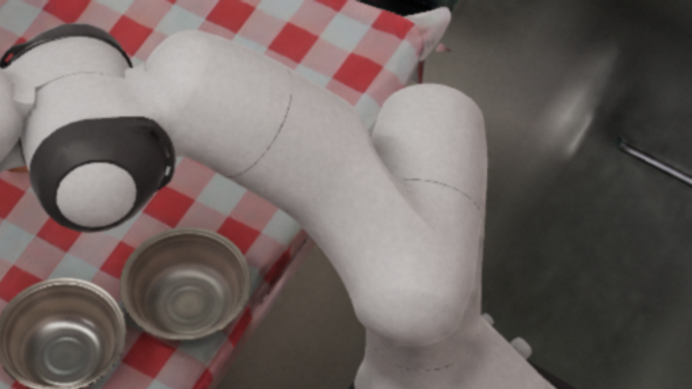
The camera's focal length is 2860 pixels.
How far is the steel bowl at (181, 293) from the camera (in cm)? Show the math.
True size ≈ 13.4 cm
Edge pixels: (119, 283), (251, 283)
Size in pixels = 251 − 119 = 132 px
Depth = focal length × true size / size in pixels = 2860 × 13.4 / 132 = 290.3 cm
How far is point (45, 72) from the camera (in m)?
2.44
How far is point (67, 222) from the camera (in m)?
2.39
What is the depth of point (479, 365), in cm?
274.2
